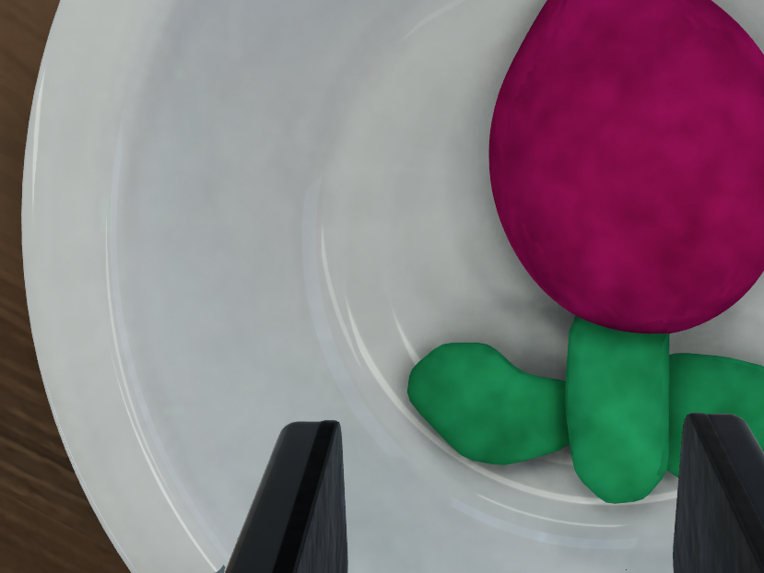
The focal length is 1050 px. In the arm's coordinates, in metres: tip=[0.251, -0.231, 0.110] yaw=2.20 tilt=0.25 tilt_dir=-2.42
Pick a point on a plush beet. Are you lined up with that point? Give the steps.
Plush beet: pixel (656, 239)
Going straight down, the gripper lands at: (504, 364)
Gap right in the image ≈ 0.027 m
Gap up in the image ≈ 0.027 m
Image right, in the arm's axes = (cos(yaw), sin(yaw)) = (cos(2.20), sin(2.20)) = (-0.589, 0.808)
Image up, in the arm's axes = (-sin(yaw), cos(yaw)) = (-0.808, -0.589)
Move = gap right · image right + gap up · image up = 0.027 · (-0.589, 0.808) + 0.027 · (-0.808, -0.589) = (-0.038, 0.006) m
New position = tip + move = (0.251, -0.231) + (-0.038, 0.006) = (0.213, -0.225) m
Distance to move = √((-0.038)² + 0.006²) = 0.038 m
Lined up (within 0.02 m)? 0.038 ≥ 0.02, so no
